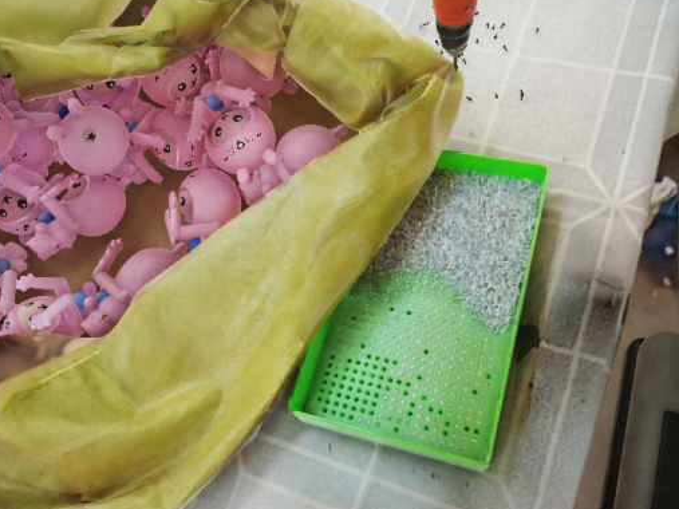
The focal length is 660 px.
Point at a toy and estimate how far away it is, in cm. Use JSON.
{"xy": [231, 142], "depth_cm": 53.6}
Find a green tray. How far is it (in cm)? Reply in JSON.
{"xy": [451, 381], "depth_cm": 49.7}
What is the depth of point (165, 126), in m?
0.574
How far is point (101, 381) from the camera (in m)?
0.472
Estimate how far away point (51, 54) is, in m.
0.421
